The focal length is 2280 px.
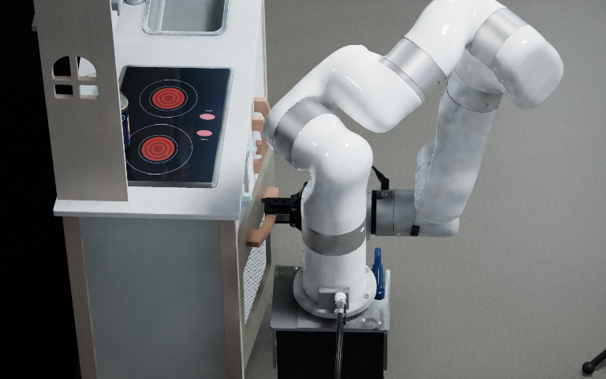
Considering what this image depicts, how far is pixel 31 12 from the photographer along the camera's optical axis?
4550mm

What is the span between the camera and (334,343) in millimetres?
3417

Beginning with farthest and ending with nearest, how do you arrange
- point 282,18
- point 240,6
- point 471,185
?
point 282,18 > point 240,6 > point 471,185

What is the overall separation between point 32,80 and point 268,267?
810mm

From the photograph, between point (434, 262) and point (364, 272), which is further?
point (434, 262)

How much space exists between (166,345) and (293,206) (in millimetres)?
303

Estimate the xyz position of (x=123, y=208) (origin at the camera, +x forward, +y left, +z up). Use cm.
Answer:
(341.8, 26.9, -2.9)

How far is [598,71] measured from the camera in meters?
4.40

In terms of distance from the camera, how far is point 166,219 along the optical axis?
345.9 cm

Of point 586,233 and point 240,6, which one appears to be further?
point 586,233

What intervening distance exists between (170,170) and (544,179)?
37.48 inches

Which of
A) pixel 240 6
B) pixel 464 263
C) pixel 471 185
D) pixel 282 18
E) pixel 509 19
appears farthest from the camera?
pixel 282 18

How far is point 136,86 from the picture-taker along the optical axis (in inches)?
142.47

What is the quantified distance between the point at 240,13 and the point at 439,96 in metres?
0.70

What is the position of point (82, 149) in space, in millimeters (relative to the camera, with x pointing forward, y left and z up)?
(3363, 325, 59)

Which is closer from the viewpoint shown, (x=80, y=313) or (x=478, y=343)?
(x=80, y=313)

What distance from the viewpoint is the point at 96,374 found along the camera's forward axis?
12.108ft

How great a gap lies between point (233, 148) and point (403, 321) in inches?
22.42

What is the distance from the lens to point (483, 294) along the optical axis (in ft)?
13.00

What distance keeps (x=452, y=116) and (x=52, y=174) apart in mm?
1011

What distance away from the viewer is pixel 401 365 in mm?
3841

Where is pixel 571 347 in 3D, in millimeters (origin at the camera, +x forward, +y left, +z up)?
(3867, -455, -267)

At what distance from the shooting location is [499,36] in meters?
3.26
